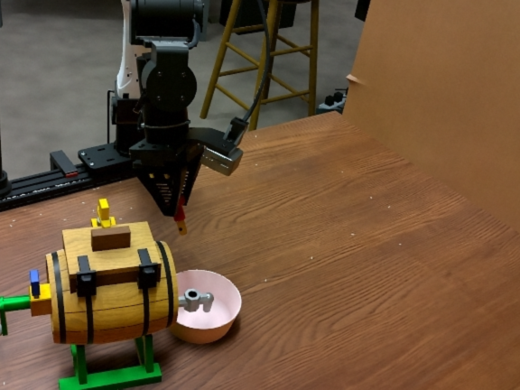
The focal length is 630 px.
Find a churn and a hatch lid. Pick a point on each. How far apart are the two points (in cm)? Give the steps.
Churn: pixel (146, 311), depth ≈ 76.6 cm
Hatch lid: pixel (80, 246), depth ≈ 76.4 cm
Gap in the image plane ≈ 11.2 cm
Depth gap = 76.6 − 76.4 = 0.2 cm
Total distance = √(gap in the image plane² + depth gap²) = √(11.2² + 0.2²) = 11.2 cm
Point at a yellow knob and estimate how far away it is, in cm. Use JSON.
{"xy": [105, 218], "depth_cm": 79.7}
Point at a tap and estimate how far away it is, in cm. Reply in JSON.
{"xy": [205, 299], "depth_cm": 86.5}
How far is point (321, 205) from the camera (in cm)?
121.7
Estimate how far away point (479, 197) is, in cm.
125.9
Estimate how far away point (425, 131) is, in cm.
132.9
